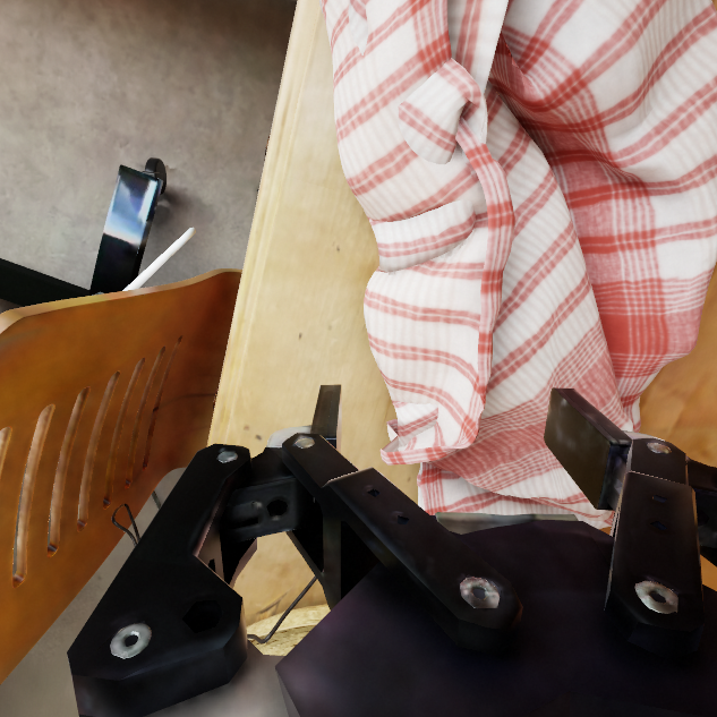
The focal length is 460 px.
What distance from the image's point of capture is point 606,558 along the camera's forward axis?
0.277 feet

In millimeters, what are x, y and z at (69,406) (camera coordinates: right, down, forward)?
(-248, 40, 384)

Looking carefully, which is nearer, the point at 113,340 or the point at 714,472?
the point at 714,472

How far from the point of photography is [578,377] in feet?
0.915

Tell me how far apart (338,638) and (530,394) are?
0.731 ft

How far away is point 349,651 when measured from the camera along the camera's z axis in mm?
67

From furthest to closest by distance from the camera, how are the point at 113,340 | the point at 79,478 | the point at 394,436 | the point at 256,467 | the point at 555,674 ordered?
the point at 79,478
the point at 113,340
the point at 394,436
the point at 256,467
the point at 555,674

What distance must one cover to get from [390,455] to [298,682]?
0.231 m

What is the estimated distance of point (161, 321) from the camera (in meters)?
0.453

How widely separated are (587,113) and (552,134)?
0.097 feet

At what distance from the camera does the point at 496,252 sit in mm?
208

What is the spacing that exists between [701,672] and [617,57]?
0.230m

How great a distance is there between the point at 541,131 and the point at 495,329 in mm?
111

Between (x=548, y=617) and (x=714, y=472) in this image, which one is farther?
(x=714, y=472)

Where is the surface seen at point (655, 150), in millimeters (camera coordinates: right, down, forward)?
(146, -103, 230)

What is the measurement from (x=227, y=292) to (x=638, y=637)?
608mm

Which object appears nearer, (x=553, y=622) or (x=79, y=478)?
(x=553, y=622)

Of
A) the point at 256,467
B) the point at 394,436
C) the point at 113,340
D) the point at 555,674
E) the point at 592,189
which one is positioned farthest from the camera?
the point at 113,340

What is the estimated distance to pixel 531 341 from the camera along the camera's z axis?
0.843ft

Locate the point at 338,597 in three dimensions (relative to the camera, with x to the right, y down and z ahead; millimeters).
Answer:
(-5, 51, 99)

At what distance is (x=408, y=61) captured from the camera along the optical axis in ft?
0.633

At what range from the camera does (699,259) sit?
0.831 ft

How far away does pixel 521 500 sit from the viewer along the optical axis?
1.123ft
